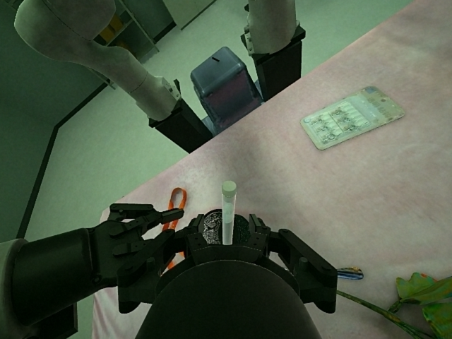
[request] How far must the jaws travel forward to reach the level of the orange lanyard located at (183, 203)? Roughly is fine. Tell me briefly.
[reply] 25 cm along the approach axis.
[request] side-to-side offset of the orange lanyard located at (183, 203) from fingertips
Roughly is fine. Tell me briefly.
[reply] 13 cm left, approximately.
[request] After going 4 cm forward, am I still short of the slender cylinder located at (227, 236)? Answer yes or no.
[reply] yes
[request] How far forward until the jaws are level with the fork? Roughly is fine. Tell me briefly.
[reply] About 5 cm, forward only.
[request] find the forward offset of pixel (292, 206) from the fingertips along the approach axis
Roughly is fine. Tell me briefly.
[reply] 14 cm along the approach axis.
[request] What's the distance from the claw tips to pixel (406, 119)? Roughly is fine. Tell me briefly.
[reply] About 42 cm.
[request] For alignment with pixel (316, 242), what lateral step should the arm take? Roughly is fine. Tell me briefly.
[reply] 17 cm right, more or less.
[request] How much does the wrist need to advance for the fingertips to be even with pixel (316, 242)? Roughly is fine. Tell me briefly.
[reply] About 9 cm along the axis.
